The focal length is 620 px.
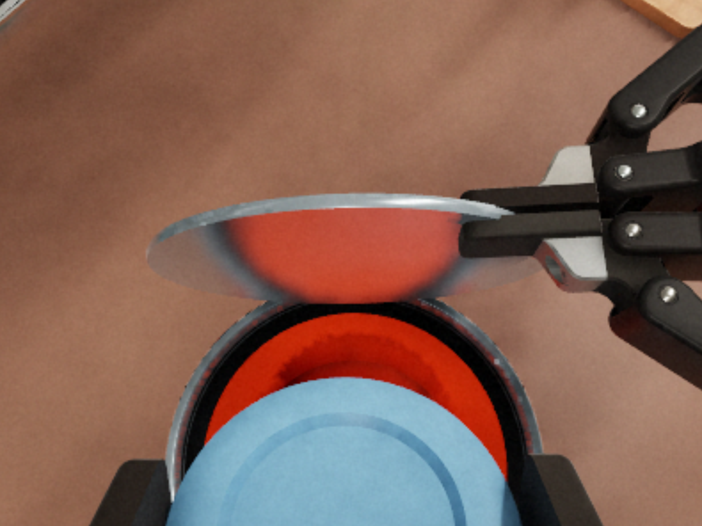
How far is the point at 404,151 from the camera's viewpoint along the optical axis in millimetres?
558

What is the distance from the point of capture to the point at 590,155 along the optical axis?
179 mm

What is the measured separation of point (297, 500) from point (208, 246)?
114 millimetres

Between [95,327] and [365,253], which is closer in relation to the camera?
[365,253]

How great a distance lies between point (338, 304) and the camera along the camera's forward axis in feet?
1.01

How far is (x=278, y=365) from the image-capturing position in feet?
1.41

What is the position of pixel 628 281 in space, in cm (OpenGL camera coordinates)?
(7.6, -0.5, -16.9)

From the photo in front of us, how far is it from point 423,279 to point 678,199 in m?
0.10

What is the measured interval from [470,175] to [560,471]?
47.9 cm

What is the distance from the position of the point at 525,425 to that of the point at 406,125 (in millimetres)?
353

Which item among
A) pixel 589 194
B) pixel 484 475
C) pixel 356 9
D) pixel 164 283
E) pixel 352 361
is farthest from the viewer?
pixel 356 9

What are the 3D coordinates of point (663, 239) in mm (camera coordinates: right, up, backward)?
(84, 6, -166)

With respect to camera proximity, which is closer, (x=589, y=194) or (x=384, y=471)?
(x=384, y=471)

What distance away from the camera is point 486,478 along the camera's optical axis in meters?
0.10

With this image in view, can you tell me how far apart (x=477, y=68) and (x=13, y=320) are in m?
0.47

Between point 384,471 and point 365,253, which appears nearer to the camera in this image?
point 384,471

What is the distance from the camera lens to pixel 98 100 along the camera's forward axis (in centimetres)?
57.7

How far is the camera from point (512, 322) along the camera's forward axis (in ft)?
1.66

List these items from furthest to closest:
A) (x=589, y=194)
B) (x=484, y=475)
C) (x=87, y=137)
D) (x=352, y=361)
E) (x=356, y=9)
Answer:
(x=356, y=9)
(x=87, y=137)
(x=352, y=361)
(x=589, y=194)
(x=484, y=475)

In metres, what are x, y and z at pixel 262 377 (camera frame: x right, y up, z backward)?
(-0.061, -0.078, -0.422)

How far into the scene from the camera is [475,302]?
1.678 ft

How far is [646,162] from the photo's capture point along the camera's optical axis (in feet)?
0.56

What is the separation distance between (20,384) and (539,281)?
0.43m
